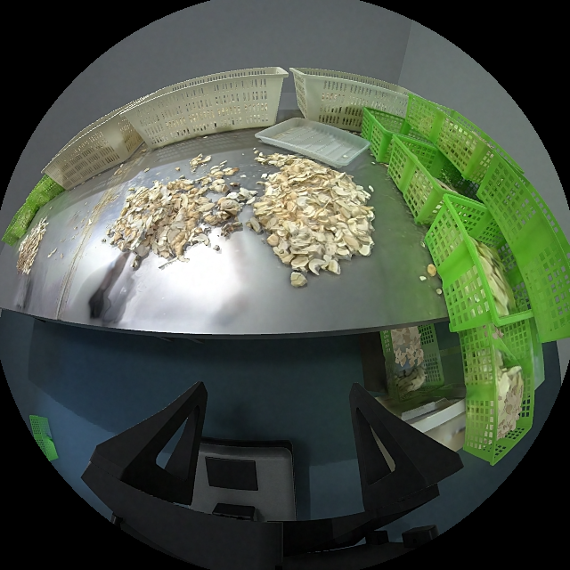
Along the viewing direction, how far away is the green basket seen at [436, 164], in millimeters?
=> 356 millimeters
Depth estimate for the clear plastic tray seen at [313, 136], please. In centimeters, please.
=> 47.2 centimeters
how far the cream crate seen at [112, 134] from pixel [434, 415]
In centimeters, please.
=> 114.7 centimeters
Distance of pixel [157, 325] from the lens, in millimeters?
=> 249 millimeters
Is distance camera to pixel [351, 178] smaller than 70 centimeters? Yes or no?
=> Yes
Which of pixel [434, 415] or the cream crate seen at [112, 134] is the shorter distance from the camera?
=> Pixel [434, 415]
